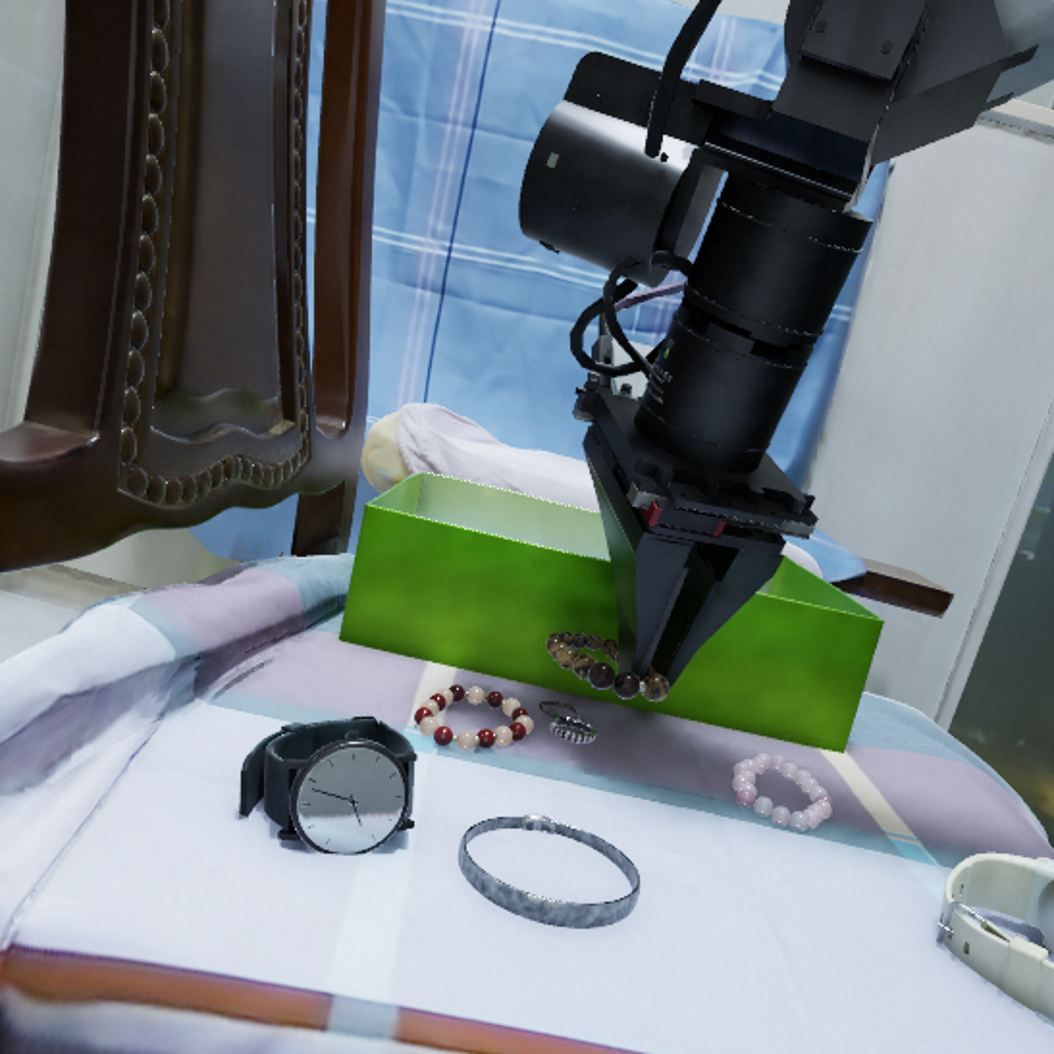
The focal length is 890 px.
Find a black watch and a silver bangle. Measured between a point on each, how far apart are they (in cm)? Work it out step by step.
Black watch: at (345, 760), depth ≈ 26.5 cm
Silver bangle: at (582, 918), depth ≈ 25.6 cm
Gap in the image plane ≈ 8.3 cm
Depth gap = 26.5 - 25.6 = 0.9 cm
Straight-line distance = √(gap in the image plane² + depth gap²) = √(8.3² + 0.9²) = 8.3 cm
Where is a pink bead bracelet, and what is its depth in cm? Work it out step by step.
Position in the image: (781, 816)
Edges: (734, 767), (830, 815)
Span in the image = √((830 - 734)² + (815 - 767)²) = 107 px
Actual span ≈ 4.5 cm
Distance = focal length × actual span / span in the image = 890 × 4.5 / 107 = 37.4 cm
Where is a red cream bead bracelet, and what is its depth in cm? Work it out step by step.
Position in the image: (467, 742)
Edges: (420, 707), (529, 732)
Span in the image = √((529 - 420)² + (732 - 707)²) = 112 px
Actual span ≈ 4.9 cm
Distance = focal length × actual span / span in the image = 890 × 4.9 / 112 = 38.9 cm
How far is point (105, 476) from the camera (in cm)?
30.3
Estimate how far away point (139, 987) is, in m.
0.204
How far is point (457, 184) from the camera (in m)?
1.285
